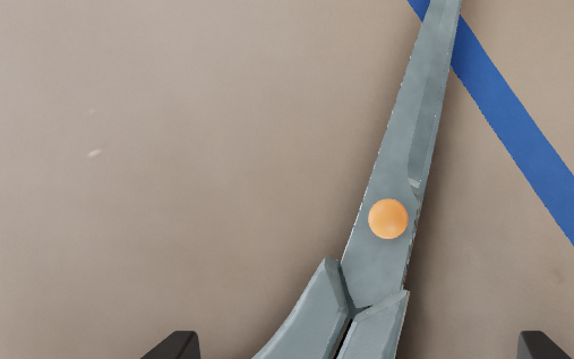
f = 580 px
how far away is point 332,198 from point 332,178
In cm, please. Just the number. 0.6
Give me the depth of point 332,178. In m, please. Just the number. 0.158
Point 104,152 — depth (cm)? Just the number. 17.9
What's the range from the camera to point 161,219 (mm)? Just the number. 170
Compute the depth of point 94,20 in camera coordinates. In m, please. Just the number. 0.189
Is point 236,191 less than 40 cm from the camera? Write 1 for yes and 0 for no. 1
